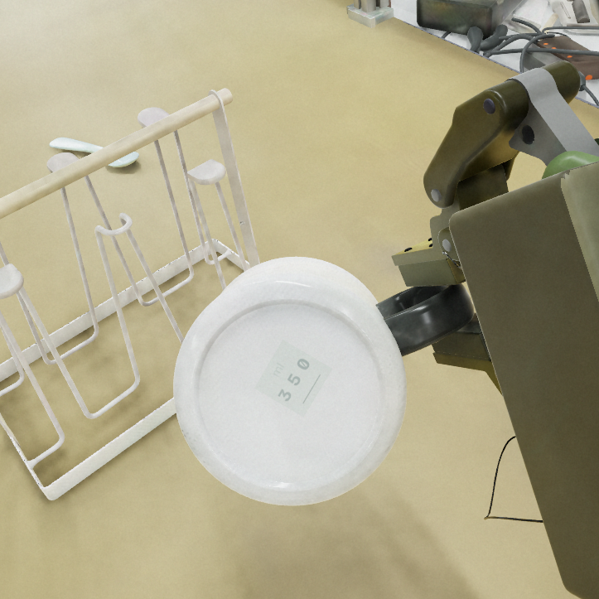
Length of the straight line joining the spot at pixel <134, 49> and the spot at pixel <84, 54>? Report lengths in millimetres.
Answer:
88
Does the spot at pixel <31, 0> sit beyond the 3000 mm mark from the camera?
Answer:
No.
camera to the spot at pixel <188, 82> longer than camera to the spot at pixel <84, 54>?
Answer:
No.
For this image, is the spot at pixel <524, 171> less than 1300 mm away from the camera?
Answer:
Yes.
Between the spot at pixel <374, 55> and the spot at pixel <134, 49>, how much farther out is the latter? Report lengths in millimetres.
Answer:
140
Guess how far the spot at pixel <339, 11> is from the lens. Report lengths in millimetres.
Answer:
990
